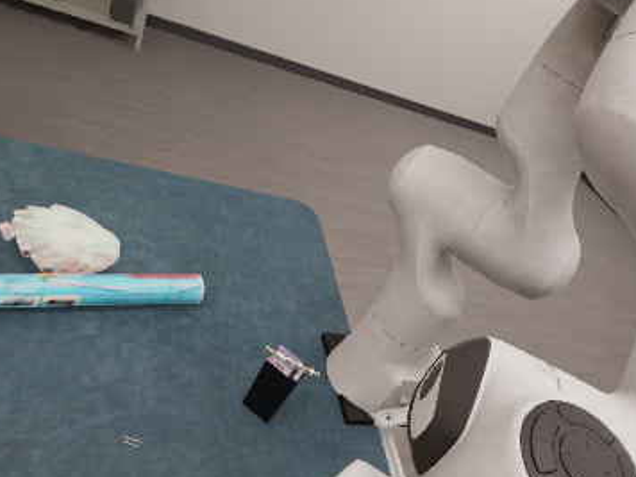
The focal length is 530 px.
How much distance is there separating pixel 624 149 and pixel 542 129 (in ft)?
0.773

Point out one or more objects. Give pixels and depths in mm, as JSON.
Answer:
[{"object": "light blue roll", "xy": [13, 284], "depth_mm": 691}, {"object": "black box", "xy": [268, 384], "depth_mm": 691}]

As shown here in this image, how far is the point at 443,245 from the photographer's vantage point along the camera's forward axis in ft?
2.178

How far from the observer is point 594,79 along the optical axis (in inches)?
14.33

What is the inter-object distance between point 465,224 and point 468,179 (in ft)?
0.179

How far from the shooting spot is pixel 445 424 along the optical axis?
12.41 inches

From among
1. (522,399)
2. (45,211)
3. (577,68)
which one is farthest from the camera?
(45,211)

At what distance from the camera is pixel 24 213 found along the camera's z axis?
30.90 inches

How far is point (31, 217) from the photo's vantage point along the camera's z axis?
0.779 metres

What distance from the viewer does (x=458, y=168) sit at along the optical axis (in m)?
0.650

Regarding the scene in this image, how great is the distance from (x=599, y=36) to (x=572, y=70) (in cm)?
3.5

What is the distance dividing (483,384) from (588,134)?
180 millimetres

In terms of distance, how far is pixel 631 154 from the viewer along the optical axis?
333mm

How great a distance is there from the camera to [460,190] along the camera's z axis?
638mm

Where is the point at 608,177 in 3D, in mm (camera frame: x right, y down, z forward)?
(193, -40, 357)

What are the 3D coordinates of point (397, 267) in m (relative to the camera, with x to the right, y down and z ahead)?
(0.110, 0.040, 0.729)

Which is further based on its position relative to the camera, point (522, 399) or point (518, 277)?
point (518, 277)

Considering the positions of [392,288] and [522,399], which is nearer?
[522,399]
